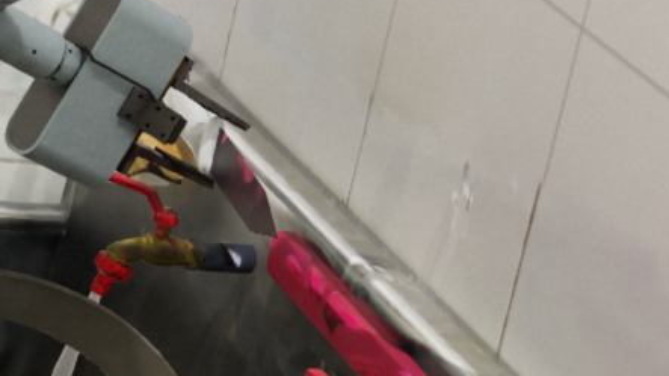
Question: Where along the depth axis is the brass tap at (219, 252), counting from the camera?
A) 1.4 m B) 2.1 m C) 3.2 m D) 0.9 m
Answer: C)

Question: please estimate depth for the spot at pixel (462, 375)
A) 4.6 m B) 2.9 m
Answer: B)

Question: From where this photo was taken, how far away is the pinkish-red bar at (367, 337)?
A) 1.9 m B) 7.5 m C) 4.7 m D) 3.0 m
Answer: D)

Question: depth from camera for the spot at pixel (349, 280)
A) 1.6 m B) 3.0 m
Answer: B)

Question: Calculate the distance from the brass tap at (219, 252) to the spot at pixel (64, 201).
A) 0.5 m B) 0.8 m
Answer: A)

